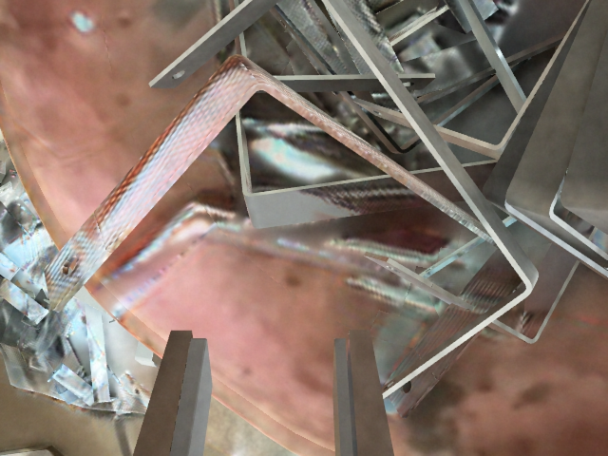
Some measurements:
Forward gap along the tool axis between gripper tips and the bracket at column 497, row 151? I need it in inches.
4.8in.

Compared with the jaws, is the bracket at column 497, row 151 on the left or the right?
Right.

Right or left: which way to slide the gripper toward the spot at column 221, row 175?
Left.

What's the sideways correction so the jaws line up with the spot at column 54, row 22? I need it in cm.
10.4cm to the left.

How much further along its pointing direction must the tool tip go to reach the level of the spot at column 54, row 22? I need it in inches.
8.1in.

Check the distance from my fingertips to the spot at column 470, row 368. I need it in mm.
167mm.

